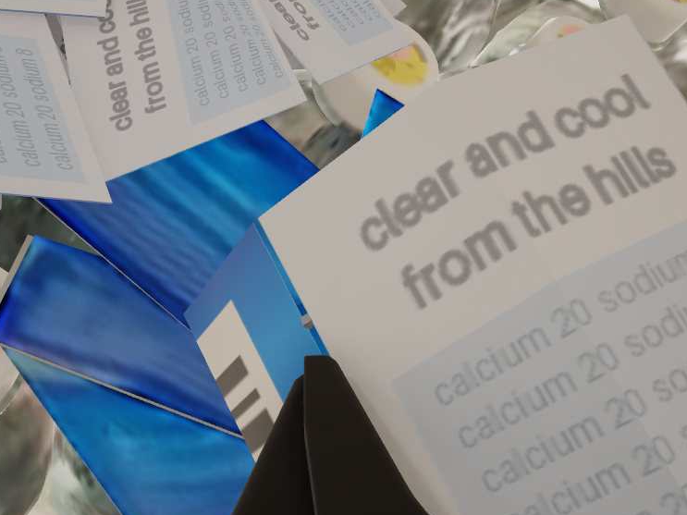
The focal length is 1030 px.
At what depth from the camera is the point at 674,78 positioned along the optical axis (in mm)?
399

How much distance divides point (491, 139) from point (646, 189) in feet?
0.058

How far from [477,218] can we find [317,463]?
3.4 cm

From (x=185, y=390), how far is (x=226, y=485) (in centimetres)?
1.9

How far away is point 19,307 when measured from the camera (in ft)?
0.591

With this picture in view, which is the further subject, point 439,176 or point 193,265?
point 193,265

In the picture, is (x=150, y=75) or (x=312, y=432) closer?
(x=312, y=432)

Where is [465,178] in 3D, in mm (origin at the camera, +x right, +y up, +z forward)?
(13, 8, 107)

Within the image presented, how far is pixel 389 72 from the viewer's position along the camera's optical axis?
0.259 metres

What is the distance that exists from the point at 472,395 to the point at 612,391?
0.048 feet

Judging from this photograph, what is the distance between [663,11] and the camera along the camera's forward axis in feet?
1.112

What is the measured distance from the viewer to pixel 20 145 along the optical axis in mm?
177

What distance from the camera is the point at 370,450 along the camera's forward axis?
0.086 m

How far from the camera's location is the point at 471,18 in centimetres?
35.1

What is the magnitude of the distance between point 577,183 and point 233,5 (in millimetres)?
130

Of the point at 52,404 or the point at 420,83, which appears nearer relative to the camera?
the point at 52,404

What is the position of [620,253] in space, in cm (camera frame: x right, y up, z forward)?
(2.8, 0.0, 10.6)

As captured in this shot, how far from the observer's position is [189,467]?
18.3cm

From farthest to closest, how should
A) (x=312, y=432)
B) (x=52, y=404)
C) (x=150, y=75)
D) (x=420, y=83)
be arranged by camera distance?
1. (x=420, y=83)
2. (x=150, y=75)
3. (x=52, y=404)
4. (x=312, y=432)

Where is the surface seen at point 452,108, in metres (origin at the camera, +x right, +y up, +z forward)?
(0.011, 0.016, 0.107)

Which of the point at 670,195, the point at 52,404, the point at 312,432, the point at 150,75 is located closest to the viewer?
the point at 312,432

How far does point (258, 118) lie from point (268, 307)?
91 millimetres

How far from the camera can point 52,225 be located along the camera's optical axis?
0.233m
